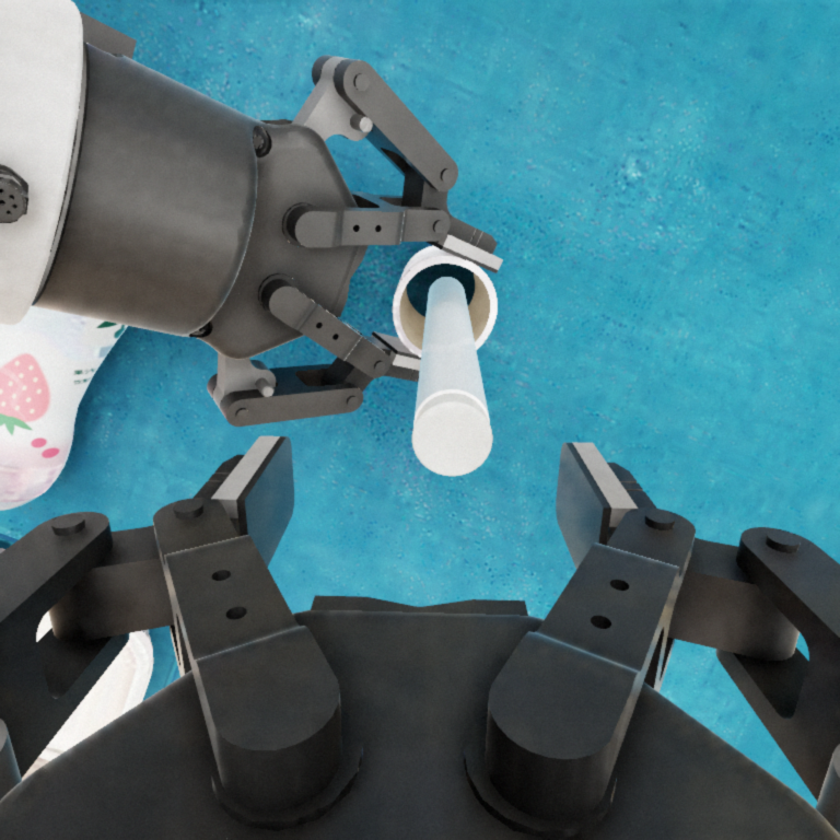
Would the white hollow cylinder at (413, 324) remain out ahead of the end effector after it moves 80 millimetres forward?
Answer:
Yes.
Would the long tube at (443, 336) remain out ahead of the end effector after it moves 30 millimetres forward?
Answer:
Yes.
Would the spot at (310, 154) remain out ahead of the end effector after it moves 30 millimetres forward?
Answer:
Yes.
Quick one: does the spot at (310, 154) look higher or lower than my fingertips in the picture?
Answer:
Higher.
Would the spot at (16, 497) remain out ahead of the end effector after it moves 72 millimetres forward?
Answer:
Yes.
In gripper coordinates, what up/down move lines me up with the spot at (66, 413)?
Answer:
Down by 45 millimetres.
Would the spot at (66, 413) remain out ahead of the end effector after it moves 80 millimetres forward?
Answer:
Yes.
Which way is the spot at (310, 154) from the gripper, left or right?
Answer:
Left.
